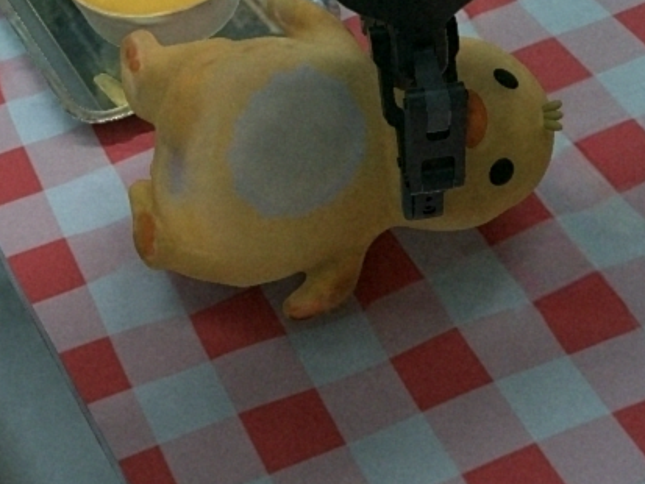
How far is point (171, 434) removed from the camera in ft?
1.891

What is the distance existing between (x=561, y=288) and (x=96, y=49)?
1.107 ft

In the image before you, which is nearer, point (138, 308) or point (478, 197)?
point (478, 197)

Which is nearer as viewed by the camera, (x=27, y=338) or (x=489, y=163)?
(x=489, y=163)

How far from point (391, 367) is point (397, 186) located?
0.093 meters

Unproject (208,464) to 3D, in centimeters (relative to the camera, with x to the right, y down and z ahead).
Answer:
(-5.4, 10.6, 56.5)

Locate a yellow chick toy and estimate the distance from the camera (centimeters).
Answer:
(228,211), 54.1 centimeters

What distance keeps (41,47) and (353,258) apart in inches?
10.92

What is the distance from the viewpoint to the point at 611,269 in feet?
2.042

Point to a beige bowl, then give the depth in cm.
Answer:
[205, 25], 71.2 cm

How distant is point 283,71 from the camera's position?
54.8 centimetres

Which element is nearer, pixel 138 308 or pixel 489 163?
pixel 489 163

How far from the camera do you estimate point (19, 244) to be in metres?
0.659

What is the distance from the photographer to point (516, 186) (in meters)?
0.577

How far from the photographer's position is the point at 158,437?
0.576 m

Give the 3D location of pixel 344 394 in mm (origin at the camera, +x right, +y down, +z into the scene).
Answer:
(11, 75, 585)

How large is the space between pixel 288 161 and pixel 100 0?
23.7cm

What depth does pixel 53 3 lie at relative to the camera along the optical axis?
788 mm

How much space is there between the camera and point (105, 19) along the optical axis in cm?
69.6
